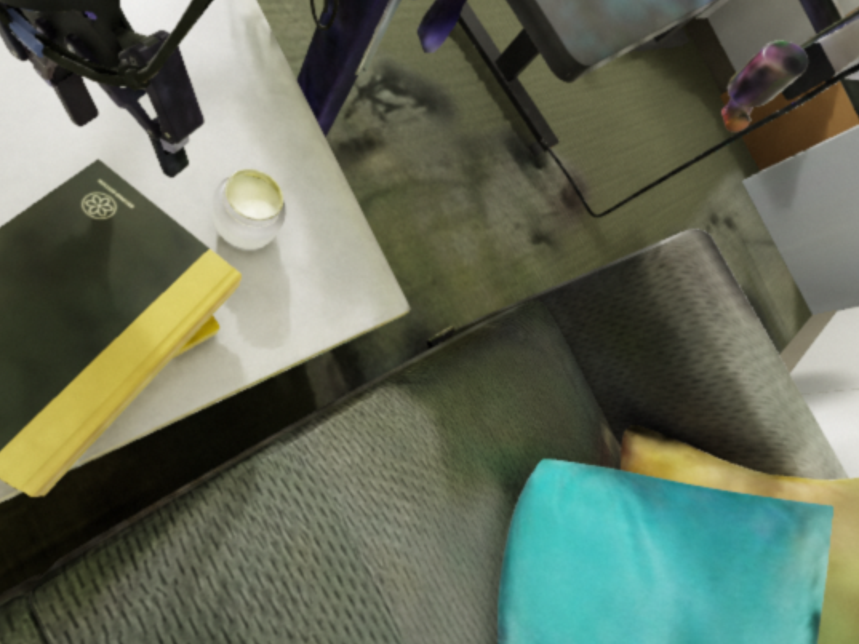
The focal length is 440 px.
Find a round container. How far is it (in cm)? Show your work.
Location: (263, 203)
Endpoints: (249, 169), (249, 249)
Apparent size = 249 - 169 = 80 px
Physical size ~ 8.5 cm
Depth = focal length * physical size / apparent size = 440 * 8.5 / 80 = 46.8 cm
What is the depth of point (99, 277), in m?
0.369
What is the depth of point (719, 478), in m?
0.626
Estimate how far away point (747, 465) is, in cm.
64.1
